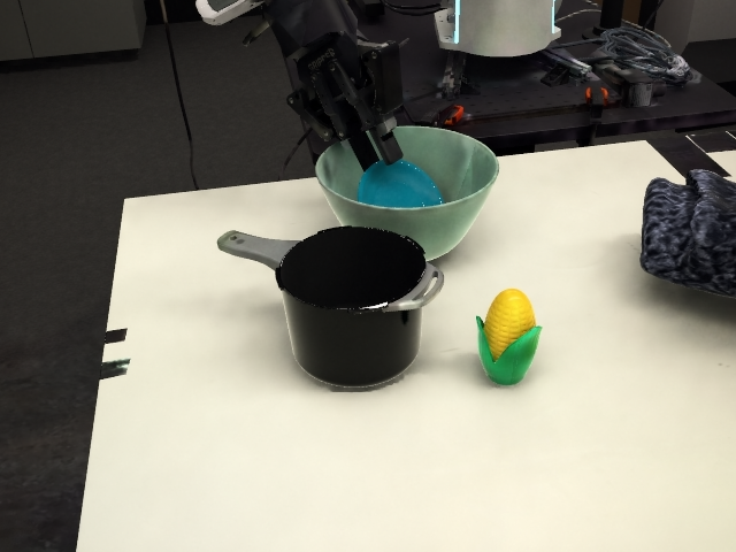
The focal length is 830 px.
Pixel (607, 346) is at a depth of 66.9 centimeters.
A straight line from the black saucepan at (346, 291) to pixel (713, 470) would be 30.9 centimeters long.
In this photo, of the black saucepan at (346, 291) and pixel (77, 442), the more distant one is pixel (77, 442).
The depth of pixel (668, 481) is 55.2 centimeters.
Comparing pixel (562, 27) with pixel (713, 470), the object at greater depth is pixel (562, 27).
Relative to the camera, pixel (160, 391) sits at a depth of 63.8 centimeters.
The distance from pixel (562, 27) to pixel (668, 481) is 110.9 centimeters.
The distance separating pixel (607, 346) and pixel (77, 442) is roughly 129.9 centimeters.
